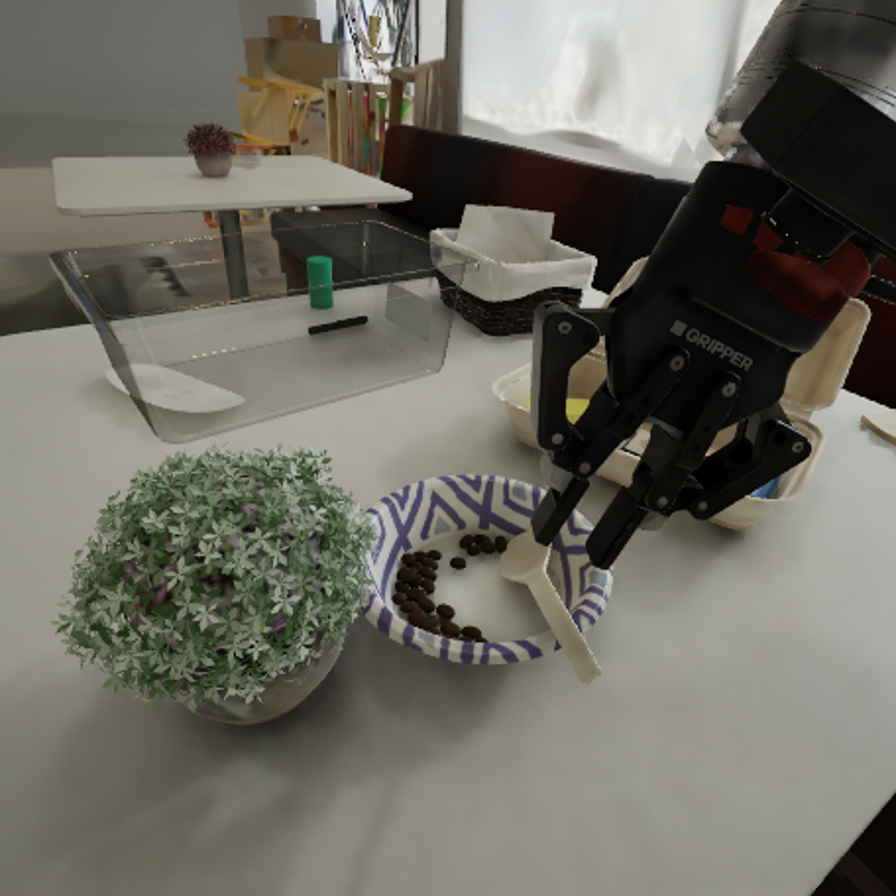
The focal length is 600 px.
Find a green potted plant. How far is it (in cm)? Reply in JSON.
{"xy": [242, 612], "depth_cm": 22.5}
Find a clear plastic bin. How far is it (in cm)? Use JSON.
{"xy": [285, 307], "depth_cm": 47.4}
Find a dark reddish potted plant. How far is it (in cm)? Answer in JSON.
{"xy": [203, 138], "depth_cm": 148.2}
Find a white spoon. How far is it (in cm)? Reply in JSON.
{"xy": [531, 568], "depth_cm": 36.5}
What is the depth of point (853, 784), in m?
0.274
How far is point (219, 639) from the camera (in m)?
0.225
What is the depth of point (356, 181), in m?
1.623
